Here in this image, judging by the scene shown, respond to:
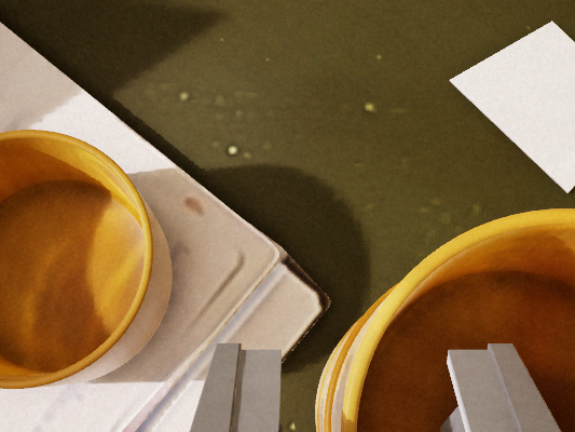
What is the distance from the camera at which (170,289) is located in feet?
1.026

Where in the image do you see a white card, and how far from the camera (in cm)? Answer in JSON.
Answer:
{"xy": [522, 81], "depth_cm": 33.8}

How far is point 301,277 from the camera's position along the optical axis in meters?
0.320

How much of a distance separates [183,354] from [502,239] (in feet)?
0.585

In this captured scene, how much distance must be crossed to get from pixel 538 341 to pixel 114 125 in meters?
0.198

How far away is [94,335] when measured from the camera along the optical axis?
0.295 m

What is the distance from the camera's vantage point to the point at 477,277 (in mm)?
192

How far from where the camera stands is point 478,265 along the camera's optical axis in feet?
0.597

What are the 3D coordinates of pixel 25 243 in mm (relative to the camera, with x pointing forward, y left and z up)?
(303, 98, -10)

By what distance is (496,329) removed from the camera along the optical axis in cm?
19.2

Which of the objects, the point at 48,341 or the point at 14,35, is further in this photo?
the point at 14,35

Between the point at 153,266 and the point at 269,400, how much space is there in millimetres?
127

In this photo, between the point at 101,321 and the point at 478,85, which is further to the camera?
the point at 478,85

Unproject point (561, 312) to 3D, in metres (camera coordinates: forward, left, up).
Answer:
(0.192, -0.066, -0.023)

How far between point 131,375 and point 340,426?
0.583 ft

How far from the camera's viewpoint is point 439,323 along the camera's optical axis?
0.192m

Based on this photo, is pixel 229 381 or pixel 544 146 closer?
pixel 229 381

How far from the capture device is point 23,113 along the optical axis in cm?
32.7
